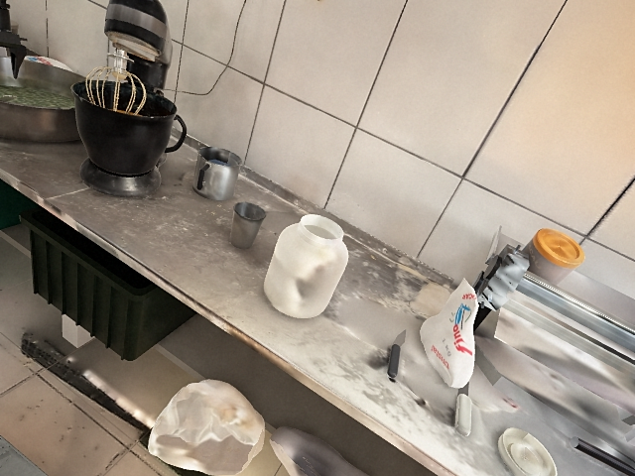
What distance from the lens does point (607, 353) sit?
0.77 metres

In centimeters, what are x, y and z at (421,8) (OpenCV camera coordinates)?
(24.9, -55.1, 90.3)

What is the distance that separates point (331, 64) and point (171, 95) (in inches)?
24.12

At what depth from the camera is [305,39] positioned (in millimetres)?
1045

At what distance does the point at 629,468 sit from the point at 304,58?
120.1 cm

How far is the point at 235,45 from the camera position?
114.0 centimetres

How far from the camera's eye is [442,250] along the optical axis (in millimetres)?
1092

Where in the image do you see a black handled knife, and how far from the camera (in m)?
(397, 348), 0.804 m

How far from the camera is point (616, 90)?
2.639 ft

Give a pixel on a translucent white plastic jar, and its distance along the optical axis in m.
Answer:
(308,268), 0.719 m

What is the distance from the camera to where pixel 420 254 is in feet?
3.69

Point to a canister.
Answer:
(549, 269)

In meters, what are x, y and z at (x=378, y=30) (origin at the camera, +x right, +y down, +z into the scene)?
(0.156, -0.530, 0.959)

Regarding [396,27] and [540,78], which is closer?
[540,78]

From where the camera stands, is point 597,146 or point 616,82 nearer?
point 616,82

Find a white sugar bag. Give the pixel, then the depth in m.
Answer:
[452,344], 0.761 m

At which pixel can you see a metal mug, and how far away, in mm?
(215,179), 1050 mm

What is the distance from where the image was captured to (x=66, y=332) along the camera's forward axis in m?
1.55

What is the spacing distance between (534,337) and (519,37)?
0.66 metres

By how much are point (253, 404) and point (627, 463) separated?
862 mm

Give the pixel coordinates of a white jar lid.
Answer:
(516, 440)

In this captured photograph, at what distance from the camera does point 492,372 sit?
832 millimetres
